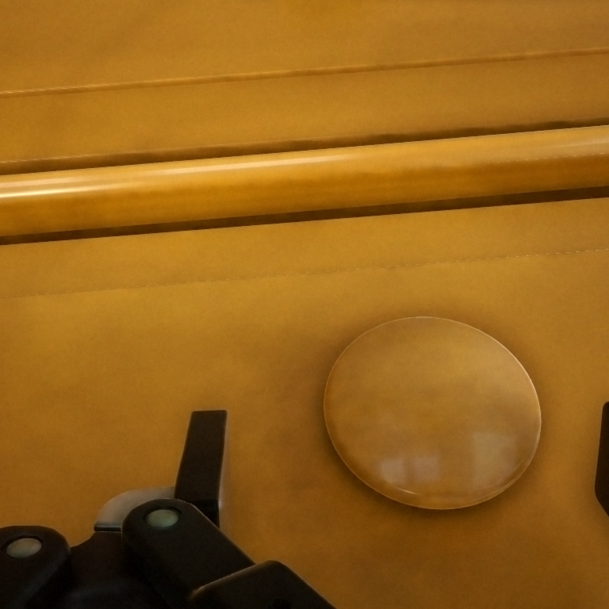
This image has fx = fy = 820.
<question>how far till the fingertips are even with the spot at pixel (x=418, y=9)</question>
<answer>Around 0.150m</answer>
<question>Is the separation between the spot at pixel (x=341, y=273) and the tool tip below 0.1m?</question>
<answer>Yes</answer>
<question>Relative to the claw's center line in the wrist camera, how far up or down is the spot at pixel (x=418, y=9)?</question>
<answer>0.087m up</answer>
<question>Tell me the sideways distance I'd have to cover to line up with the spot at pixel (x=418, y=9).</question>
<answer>0.022m right</answer>
